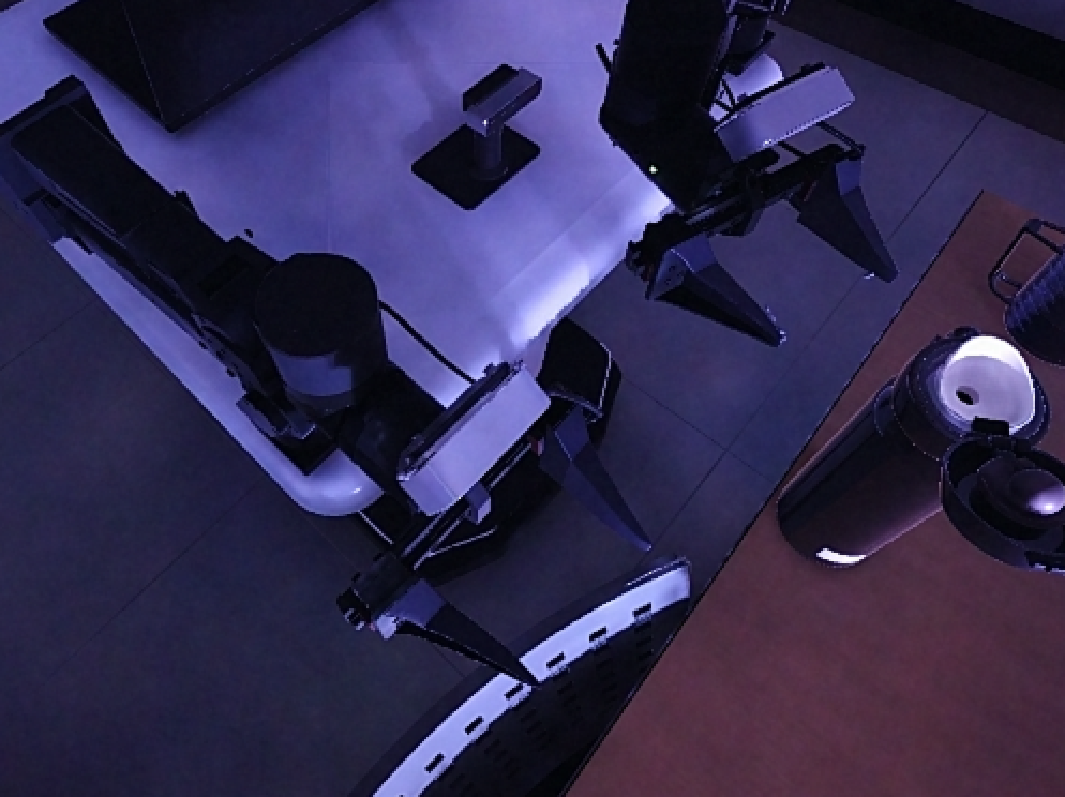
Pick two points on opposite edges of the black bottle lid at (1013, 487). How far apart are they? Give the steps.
Real size ≈ 12.5 cm
Edges: (934, 336), (1059, 574)
Size in the image = √((1059 − 934)² + (574 − 336)²) = 269 px
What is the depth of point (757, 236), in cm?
159.8
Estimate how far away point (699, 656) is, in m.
0.485
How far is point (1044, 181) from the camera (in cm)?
163.5
